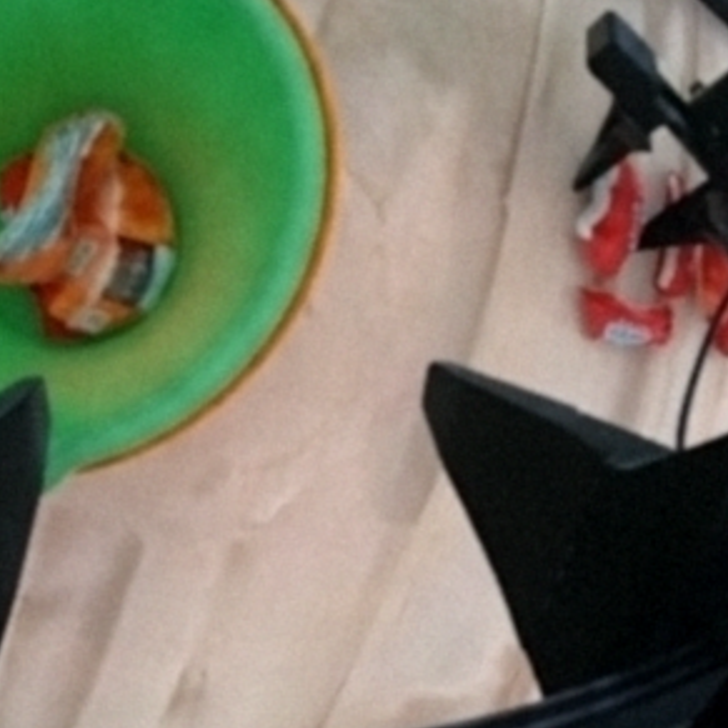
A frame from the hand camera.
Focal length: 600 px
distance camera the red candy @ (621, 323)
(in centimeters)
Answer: About 34.3 centimeters.
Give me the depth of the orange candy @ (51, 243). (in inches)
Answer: About 7.8 inches.
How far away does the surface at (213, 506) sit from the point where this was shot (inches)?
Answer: Maybe 11.1 inches.
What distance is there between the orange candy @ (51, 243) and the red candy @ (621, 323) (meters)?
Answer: It's about 0.310 meters.
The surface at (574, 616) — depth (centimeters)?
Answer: Approximately 8.0 centimeters.
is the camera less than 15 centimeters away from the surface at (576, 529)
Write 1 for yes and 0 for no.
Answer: 1
